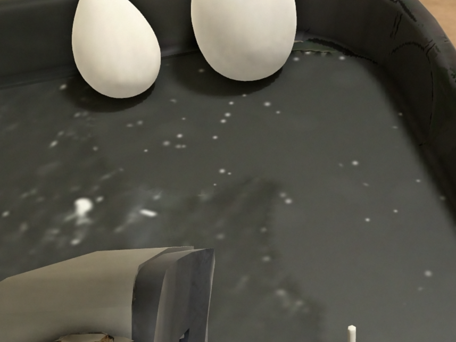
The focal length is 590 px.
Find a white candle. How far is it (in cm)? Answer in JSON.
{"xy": [119, 68], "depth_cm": 16.8}
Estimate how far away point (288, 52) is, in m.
0.180
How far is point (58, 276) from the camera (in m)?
0.063
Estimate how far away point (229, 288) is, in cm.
14.7
